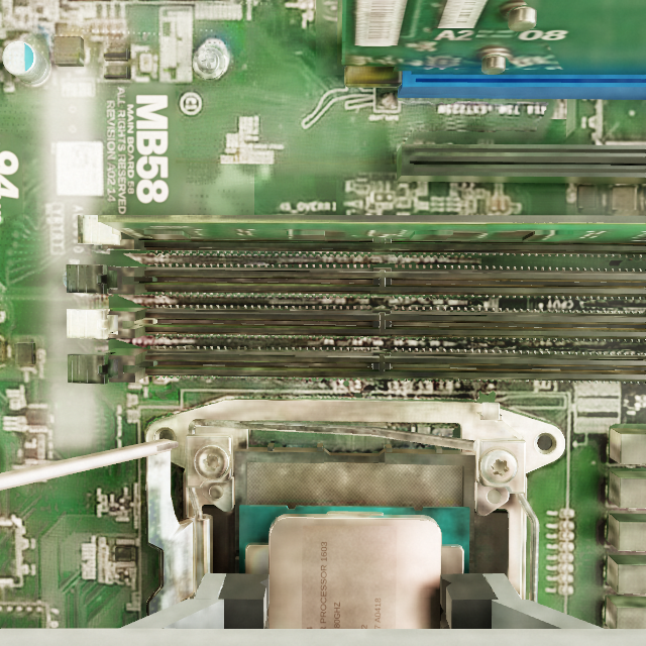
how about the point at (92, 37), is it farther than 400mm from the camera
No
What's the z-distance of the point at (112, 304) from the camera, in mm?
182
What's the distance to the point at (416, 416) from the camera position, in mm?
180
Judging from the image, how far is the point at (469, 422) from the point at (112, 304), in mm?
94
